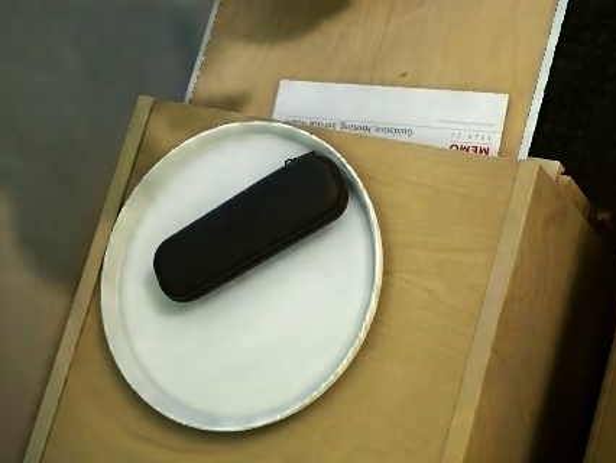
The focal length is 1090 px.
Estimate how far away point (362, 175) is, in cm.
91.5
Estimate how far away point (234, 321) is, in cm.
91.9
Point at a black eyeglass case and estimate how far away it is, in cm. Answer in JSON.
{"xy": [258, 224], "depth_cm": 88.9}
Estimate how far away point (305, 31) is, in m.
1.014
